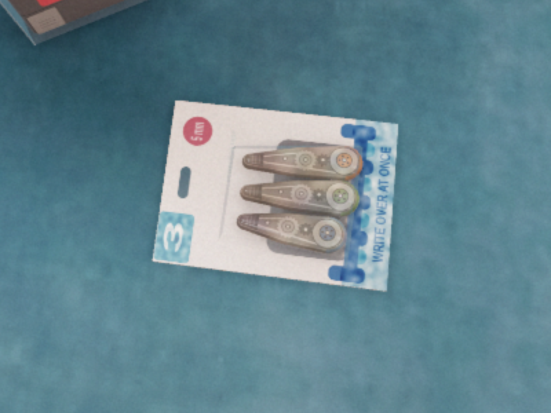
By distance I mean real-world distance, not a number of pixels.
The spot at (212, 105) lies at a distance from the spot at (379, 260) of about 17.0cm.
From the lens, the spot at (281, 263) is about 48.0cm away.
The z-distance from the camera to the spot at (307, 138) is 50.6cm.
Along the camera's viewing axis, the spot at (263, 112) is 51.2cm out.
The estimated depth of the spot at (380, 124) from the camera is 50.9cm.
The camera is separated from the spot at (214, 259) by 48.0cm.
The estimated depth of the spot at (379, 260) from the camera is 48.1cm.
